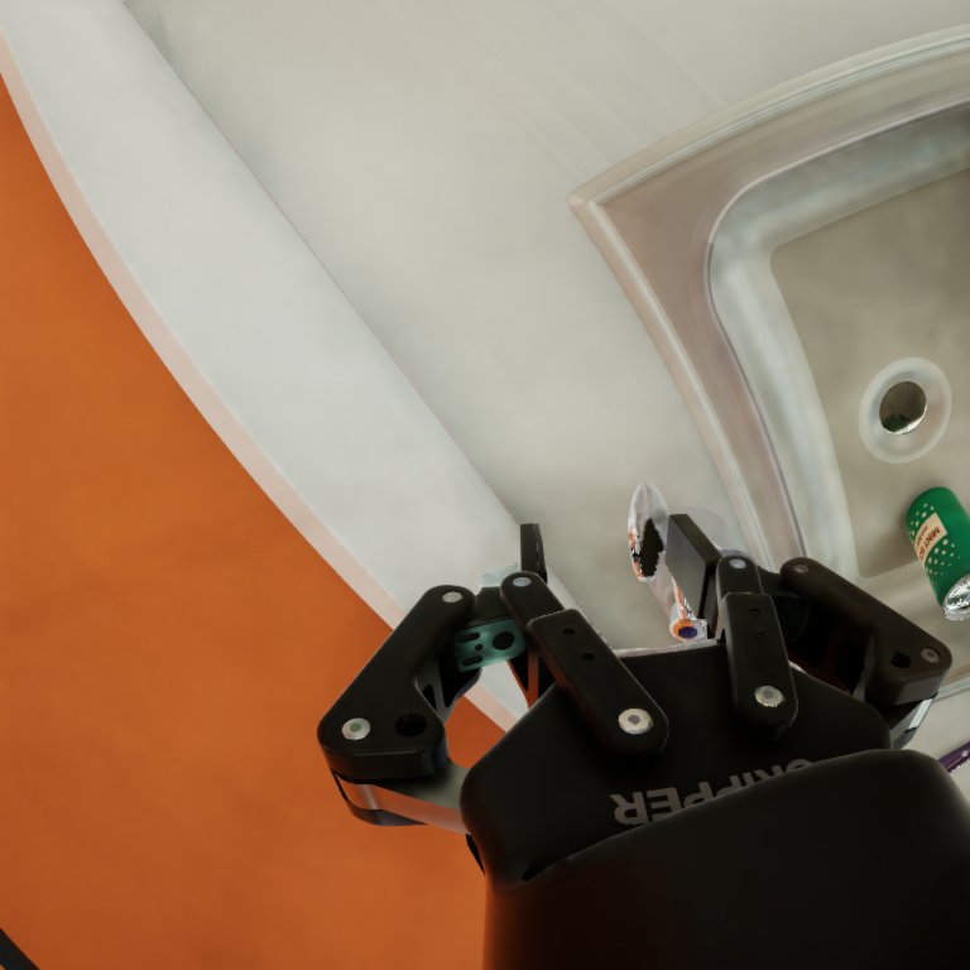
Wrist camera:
Operator: Sideways, where's the point at column 707, row 283 compared to the fingertips, in meters? Leave out the unit. Count right as positive.
Robot: +0.050
Operator: Sideways, where's the point at column 752, row 48 compared to the fingertips, in meters? Leave out the unit. Positive means right.
Robot: +0.061
Operator: Sideways, where's the point at column 219, row 29 compared to the fingertips, in meters? Leave out the unit. Use signs: + is right.
Robot: -0.196
Operator: Quick check: fingertips to the point at column 707, row 283, along the approach axis, how far, in meters? Leave out the unit.
Robot: 0.045
Operator: how far ahead of the gripper tips is the point at column 752, row 48 along its axis
Report lengths in meters. Leave out the unit.
Robot: 0.010
Operator: Seen from my wrist camera, is the point at column 219, row 29 above or below my line, and how far, in meters? Leave out the unit. Count down as positive.
Robot: -0.267
